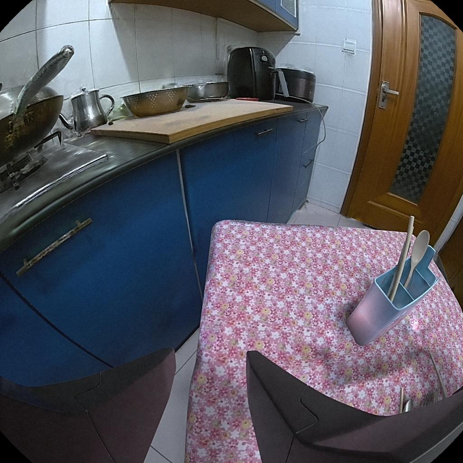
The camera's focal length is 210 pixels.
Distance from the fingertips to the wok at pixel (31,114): 43.5 centimeters.
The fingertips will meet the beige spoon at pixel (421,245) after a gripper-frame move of 32.3 centimeters to the right, 3.7 centimeters up and 17.4 centimeters forward.
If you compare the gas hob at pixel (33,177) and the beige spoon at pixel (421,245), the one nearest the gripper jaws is the beige spoon.
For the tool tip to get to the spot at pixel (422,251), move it 32.5 centimeters to the right, 2.7 centimeters up and 17.2 centimeters forward.
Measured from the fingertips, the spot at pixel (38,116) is 44.6 centimeters away.
